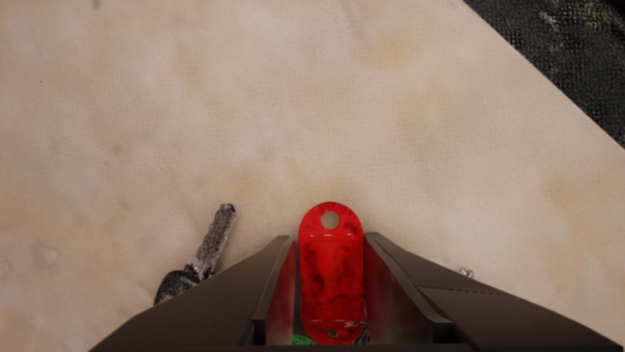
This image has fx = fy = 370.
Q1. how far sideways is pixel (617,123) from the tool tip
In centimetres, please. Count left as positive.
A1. -10.9

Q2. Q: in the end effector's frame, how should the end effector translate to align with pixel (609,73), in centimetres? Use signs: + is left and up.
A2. -10.6, 7.3

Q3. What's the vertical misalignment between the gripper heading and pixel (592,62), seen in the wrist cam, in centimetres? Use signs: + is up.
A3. 7.7

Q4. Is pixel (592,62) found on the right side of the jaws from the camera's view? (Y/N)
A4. Y

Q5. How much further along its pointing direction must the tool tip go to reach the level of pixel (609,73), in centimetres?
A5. 1.2

